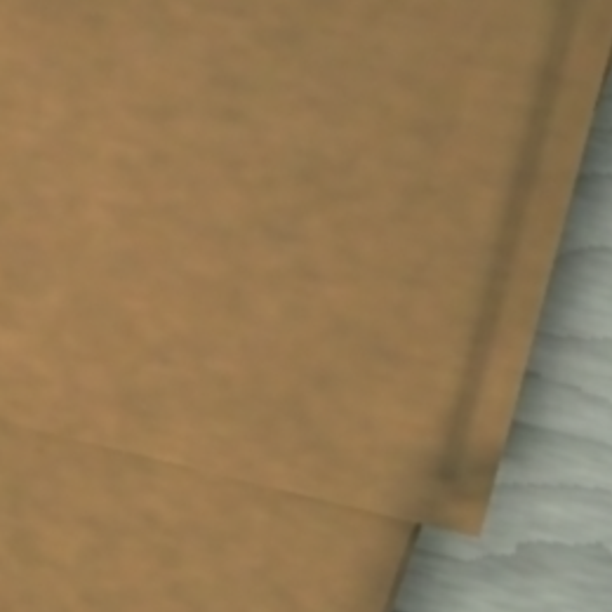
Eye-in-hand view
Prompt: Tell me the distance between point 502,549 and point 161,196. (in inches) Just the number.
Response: 2.4

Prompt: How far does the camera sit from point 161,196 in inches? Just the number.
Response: 7.2

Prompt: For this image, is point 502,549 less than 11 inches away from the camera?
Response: yes

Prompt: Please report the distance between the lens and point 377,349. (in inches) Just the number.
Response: 7.3

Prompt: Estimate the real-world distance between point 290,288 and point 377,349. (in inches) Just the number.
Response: 0.5

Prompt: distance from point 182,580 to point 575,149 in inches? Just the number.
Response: 2.7

